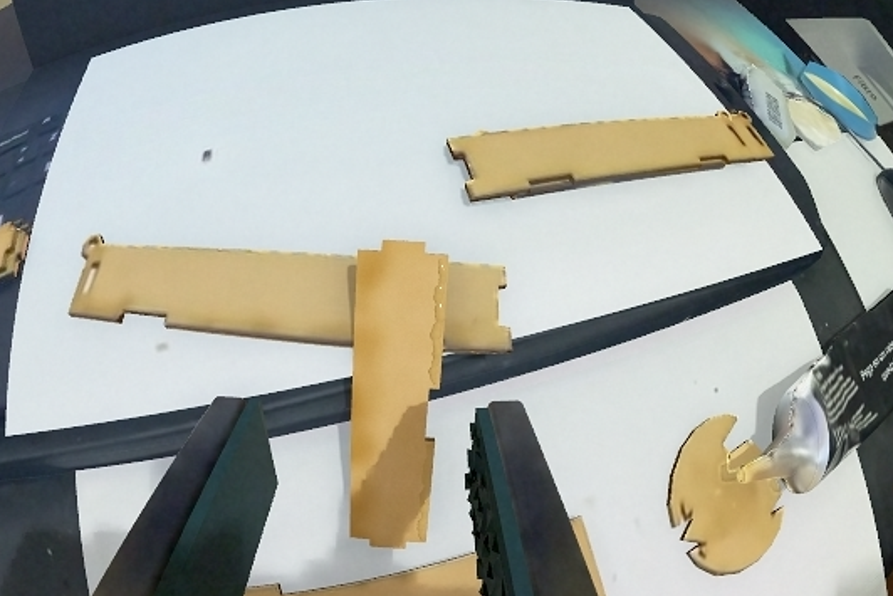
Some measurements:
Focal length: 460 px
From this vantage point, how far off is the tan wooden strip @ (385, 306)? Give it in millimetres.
107 mm

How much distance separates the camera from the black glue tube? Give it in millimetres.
112 mm

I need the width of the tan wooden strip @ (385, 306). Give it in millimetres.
18 mm

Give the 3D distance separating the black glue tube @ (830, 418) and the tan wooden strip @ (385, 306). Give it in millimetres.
162 mm

